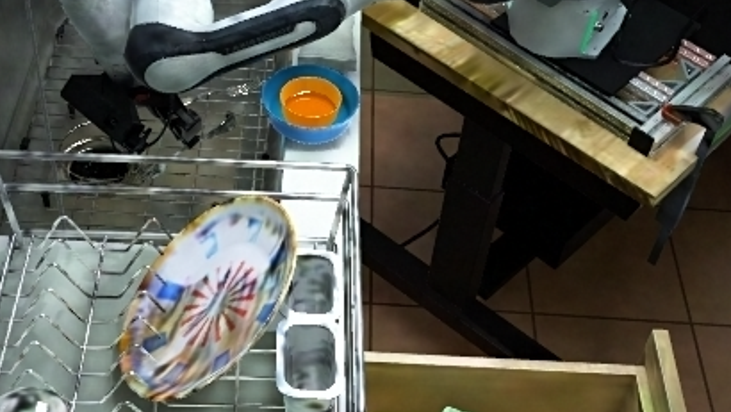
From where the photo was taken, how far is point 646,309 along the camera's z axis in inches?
93.18

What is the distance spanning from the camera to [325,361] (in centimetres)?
98.4

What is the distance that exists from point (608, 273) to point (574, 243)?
0.23 metres

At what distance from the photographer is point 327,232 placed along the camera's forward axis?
3.948 ft

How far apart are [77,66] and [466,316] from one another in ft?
2.88

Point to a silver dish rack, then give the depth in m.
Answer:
(348,371), 0.974 m

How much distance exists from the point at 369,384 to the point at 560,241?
104.1cm

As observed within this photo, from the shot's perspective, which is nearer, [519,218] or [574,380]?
[574,380]

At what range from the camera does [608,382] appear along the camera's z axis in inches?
48.42

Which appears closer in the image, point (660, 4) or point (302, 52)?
point (302, 52)

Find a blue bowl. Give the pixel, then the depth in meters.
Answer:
(344, 82), 1.329 meters

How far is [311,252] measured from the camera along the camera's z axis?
1.01m

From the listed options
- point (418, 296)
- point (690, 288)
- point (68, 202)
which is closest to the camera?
point (68, 202)

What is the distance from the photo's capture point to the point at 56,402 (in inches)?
36.29

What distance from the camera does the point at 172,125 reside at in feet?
4.87

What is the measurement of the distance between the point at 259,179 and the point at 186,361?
589 millimetres

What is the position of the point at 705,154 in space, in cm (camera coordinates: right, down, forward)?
(52.0, -7.9, 164.2)

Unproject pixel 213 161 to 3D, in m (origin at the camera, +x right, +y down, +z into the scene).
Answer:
(-0.155, -0.045, 1.090)

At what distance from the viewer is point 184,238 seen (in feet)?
3.57
